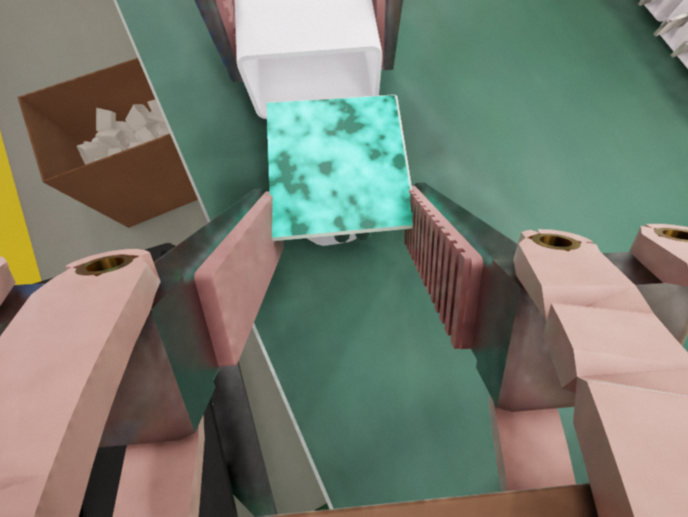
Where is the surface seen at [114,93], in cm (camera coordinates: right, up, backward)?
(-53.6, 39.1, -82.3)

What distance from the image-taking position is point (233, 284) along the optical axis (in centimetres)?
6.2

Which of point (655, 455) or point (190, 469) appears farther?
point (190, 469)

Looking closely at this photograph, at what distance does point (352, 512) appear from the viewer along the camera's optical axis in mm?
20

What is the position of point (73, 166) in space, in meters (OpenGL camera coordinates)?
(-0.628, 0.215, -0.823)

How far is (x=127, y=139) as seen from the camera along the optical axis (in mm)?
841

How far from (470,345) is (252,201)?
0.215ft

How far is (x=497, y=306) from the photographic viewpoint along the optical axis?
4.8 cm

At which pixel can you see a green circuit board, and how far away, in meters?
(348, 149), 0.103 meters

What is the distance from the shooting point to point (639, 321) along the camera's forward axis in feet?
0.087

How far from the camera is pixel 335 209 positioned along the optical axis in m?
0.097

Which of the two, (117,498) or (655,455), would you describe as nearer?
(655,455)

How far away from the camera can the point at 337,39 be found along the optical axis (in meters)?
0.108

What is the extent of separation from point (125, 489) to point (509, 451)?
5.2cm

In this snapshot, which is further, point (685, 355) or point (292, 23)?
point (292, 23)

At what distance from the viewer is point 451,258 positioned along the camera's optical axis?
0.060m

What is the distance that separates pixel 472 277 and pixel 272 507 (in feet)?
2.491

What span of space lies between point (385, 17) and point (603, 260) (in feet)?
0.371
